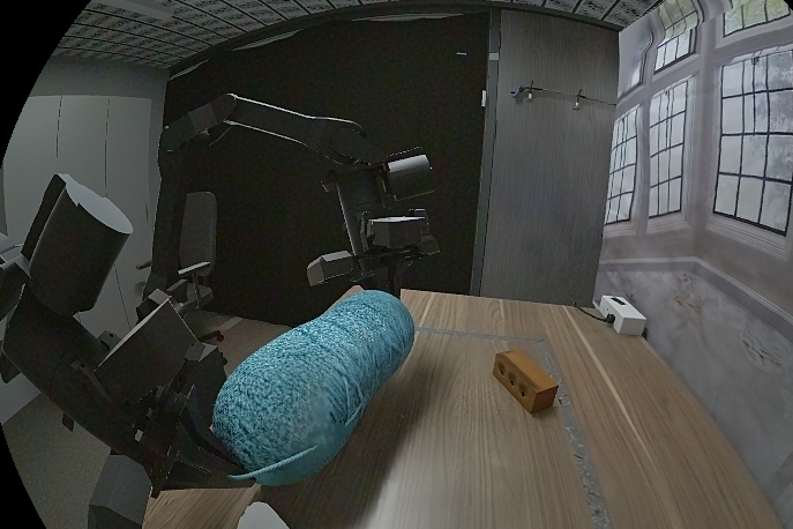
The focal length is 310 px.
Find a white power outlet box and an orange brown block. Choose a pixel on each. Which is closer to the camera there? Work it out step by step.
White power outlet box: at (618, 306), depth ≈ 66.9 cm
Orange brown block: at (524, 374), depth ≈ 41.2 cm
Comparison: 41.2 < 66.9
Answer: orange brown block
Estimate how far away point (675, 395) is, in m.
0.411
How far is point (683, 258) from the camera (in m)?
0.484
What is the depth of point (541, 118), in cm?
163.5
